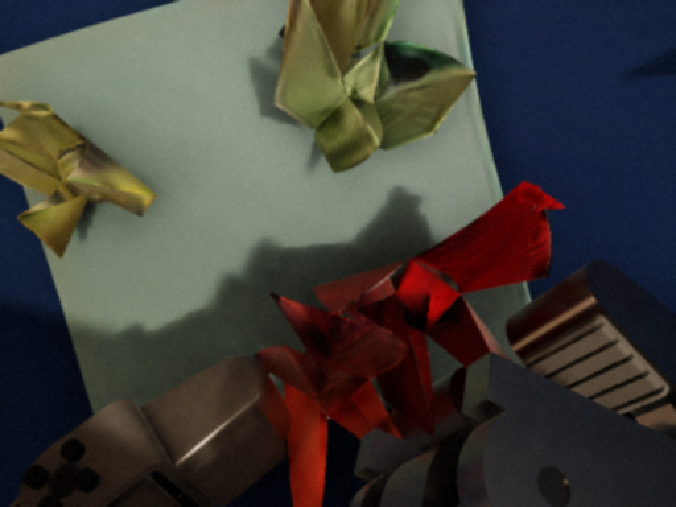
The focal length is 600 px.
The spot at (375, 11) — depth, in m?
I'd estimate 0.139 meters.
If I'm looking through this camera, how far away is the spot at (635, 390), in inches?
Roughly 4.2 inches from the viewpoint.
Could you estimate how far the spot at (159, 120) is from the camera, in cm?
Estimated at 17.9 centimeters.
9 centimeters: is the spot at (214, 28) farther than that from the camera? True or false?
True
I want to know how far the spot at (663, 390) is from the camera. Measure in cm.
10.4 centimeters from the camera.
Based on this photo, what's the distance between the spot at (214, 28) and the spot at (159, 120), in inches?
Estimated: 1.2 inches.
